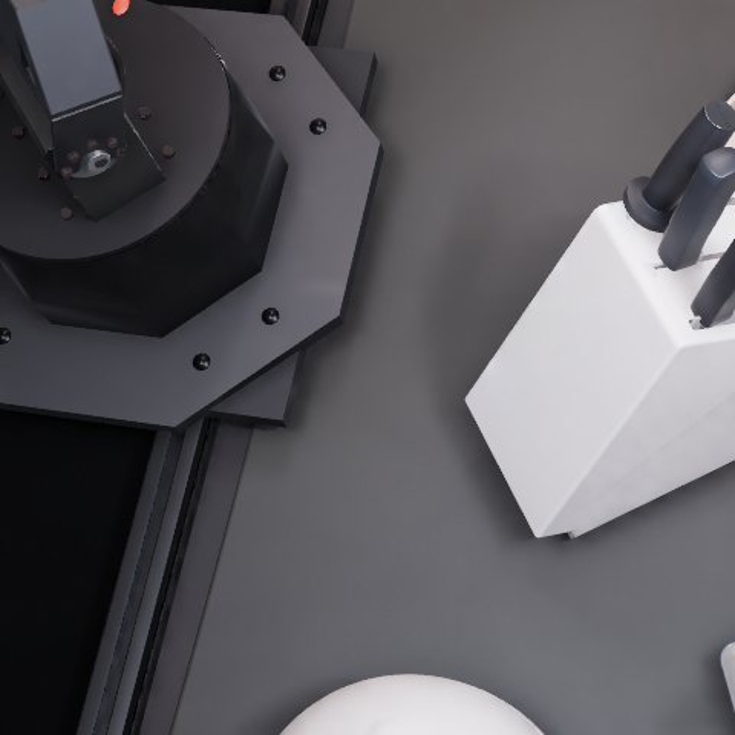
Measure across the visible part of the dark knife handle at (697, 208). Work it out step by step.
Physical size ≈ 1.6 cm
Opposite edges: (680, 199), (718, 220)
Apparent size = sqrt((718 - 680)^2 + (220 - 199)^2) = 43 px
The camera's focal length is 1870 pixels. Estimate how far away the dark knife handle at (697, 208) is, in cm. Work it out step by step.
Distance = focal length * physical size / apparent size = 1870 * 1.6 / 43 = 69.6 cm
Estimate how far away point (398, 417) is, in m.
0.81
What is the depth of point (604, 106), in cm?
85.6
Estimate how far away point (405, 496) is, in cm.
79.5
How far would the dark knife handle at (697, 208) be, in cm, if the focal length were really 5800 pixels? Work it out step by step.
Distance = focal length * physical size / apparent size = 5800 * 1.6 / 43 = 215.8 cm
